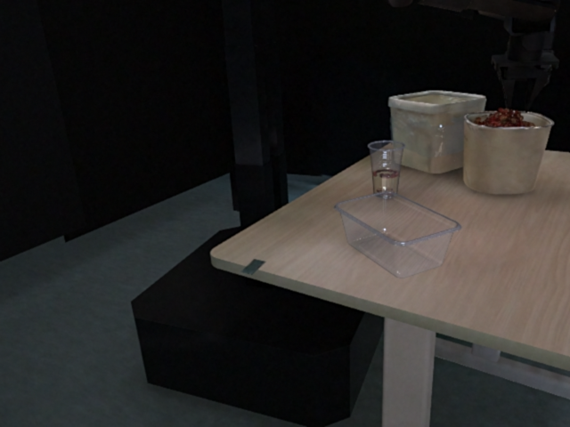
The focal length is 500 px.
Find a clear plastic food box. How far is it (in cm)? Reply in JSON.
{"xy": [375, 234], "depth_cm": 67.2}
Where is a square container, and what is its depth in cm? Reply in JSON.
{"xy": [438, 141], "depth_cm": 102.4}
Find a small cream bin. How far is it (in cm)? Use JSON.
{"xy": [484, 171], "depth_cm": 92.1}
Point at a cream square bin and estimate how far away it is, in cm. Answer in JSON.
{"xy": [407, 114], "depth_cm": 106.7}
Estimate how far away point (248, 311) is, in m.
1.26
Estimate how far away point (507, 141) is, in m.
0.88
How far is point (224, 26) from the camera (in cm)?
112.9
